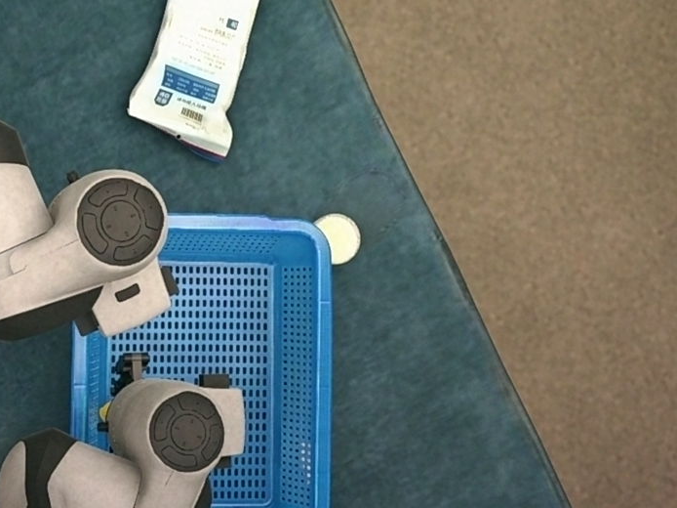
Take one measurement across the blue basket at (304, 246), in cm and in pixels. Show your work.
Real span ≈ 26.6 cm
Edge pixels: (72, 358), (331, 362)
Span in the image = sqrt((331 - 72)^2 + (362 - 358)^2) = 259 px
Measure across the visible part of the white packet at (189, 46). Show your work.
Real span ≈ 9.4 cm
Edge pixels: (157, 38), (242, 61)
Span in the image = sqrt((242 - 157)^2 + (61 - 38)^2) = 88 px
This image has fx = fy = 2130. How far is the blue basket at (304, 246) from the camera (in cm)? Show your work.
Distance = focal length * real span / span in the image = 2130 * 26.6 / 259 = 218.8 cm
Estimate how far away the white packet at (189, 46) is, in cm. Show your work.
Distance = focal length * real span / span in the image = 2130 * 9.4 / 88 = 227.5 cm
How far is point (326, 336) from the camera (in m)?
2.201
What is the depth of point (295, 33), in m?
2.327
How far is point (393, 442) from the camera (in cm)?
231.0
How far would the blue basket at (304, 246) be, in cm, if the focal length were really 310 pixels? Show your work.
Distance = focal length * real span / span in the image = 310 * 26.6 / 259 = 31.8 cm
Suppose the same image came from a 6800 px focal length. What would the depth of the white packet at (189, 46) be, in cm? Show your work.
Distance = focal length * real span / span in the image = 6800 * 9.4 / 88 = 726.4 cm
